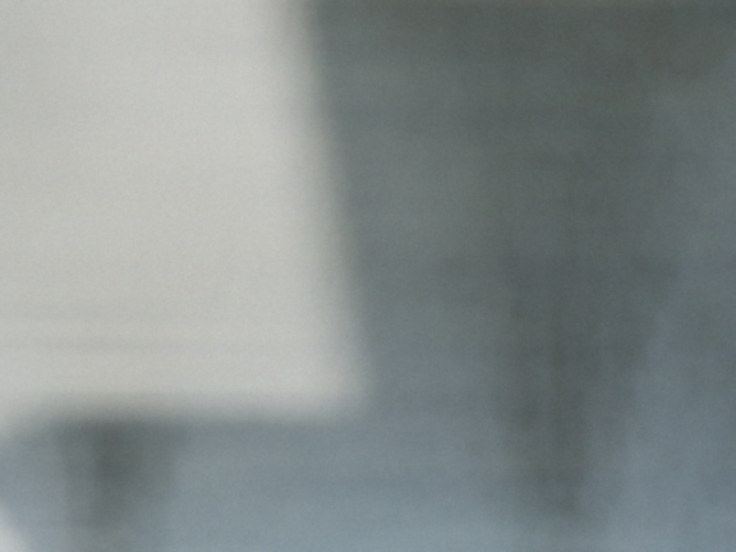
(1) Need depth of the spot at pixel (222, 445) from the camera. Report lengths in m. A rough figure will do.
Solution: 0.07 m.
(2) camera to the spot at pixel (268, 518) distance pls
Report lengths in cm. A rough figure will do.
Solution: 8 cm.
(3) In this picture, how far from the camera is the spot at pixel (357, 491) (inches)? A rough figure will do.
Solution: 3 in.
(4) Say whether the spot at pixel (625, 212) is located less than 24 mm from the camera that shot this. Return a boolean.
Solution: False
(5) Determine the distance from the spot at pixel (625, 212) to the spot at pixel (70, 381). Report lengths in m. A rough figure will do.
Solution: 0.04 m.
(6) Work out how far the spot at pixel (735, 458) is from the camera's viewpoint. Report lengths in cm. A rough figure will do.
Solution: 7 cm.
